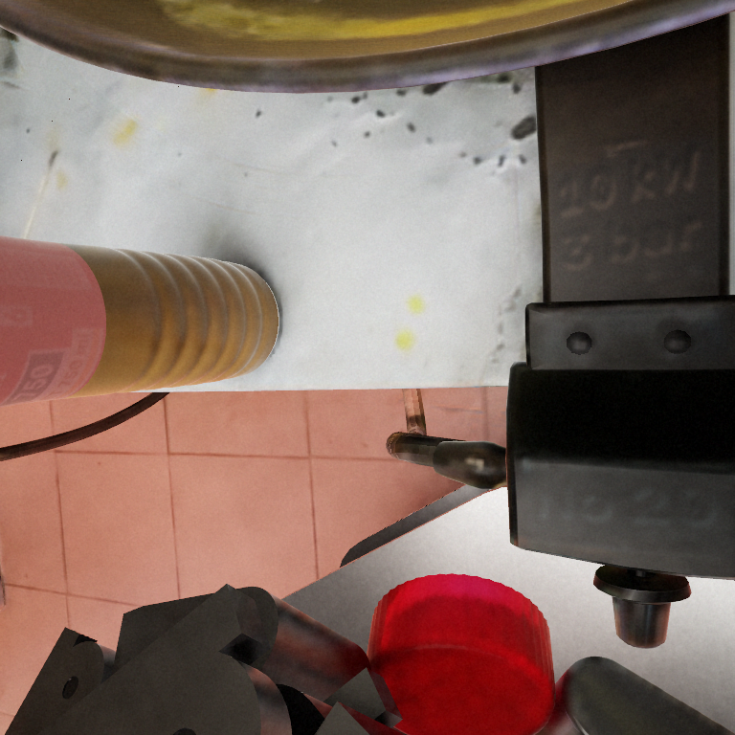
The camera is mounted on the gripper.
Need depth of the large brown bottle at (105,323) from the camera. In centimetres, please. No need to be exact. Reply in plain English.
28 cm or so.
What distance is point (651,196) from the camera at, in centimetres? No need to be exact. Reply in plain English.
Depth: 26 cm.
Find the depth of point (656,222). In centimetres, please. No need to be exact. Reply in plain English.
26 cm from the camera.
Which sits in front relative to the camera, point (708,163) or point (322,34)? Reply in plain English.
I'd say point (322,34).
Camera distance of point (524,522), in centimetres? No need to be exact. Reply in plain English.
Close to 27 cm.
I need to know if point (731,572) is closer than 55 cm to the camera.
yep
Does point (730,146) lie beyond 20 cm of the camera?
yep
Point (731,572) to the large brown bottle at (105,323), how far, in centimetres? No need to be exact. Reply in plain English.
It comes to 27 cm.
